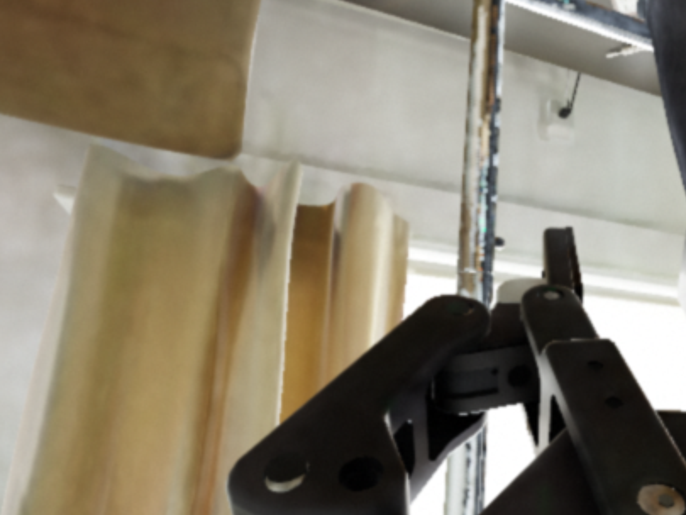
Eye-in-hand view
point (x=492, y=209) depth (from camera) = 38.6 centimetres
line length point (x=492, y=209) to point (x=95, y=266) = 88.1 centimetres
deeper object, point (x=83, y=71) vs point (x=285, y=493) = Point (x=83, y=71)
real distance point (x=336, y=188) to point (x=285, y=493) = 129.9 centimetres
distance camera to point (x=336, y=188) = 136.9 centimetres
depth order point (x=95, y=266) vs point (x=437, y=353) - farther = Point (x=95, y=266)
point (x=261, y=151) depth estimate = 145.8 centimetres
